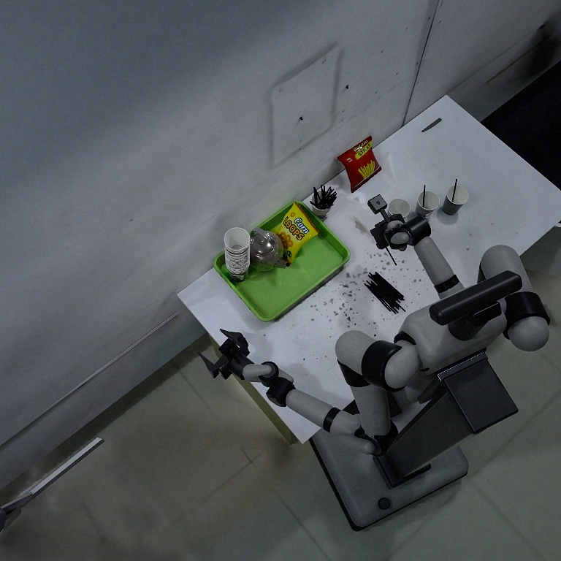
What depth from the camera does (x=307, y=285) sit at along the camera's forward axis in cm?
195.2

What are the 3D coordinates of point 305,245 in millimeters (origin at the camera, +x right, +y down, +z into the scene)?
(81, -111, 2007)

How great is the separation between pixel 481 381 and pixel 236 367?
65.0 cm

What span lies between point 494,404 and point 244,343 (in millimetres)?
682

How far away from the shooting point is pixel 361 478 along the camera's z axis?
222.3 cm

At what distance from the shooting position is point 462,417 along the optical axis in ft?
4.306

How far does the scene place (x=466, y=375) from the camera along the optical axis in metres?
1.318

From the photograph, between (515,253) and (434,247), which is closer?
(515,253)

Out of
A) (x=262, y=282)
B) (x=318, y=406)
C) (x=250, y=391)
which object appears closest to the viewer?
(x=318, y=406)

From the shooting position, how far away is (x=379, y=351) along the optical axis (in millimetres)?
1258

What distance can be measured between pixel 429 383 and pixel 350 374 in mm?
183

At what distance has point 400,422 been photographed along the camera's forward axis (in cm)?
230.1

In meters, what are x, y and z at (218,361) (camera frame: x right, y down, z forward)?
(-0.166, 0.219, 1.681)

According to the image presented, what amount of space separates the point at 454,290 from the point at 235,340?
0.602 meters

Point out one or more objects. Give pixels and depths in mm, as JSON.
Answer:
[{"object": "metal kettle", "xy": [255, 263], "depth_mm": 1912}, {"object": "yellow snack bag", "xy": [292, 223], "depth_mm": 1945}, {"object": "red snack bag", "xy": [359, 174], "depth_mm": 2043}]

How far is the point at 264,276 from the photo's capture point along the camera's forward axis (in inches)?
77.33

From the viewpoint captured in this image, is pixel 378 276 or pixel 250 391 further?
pixel 250 391

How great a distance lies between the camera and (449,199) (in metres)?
1.971
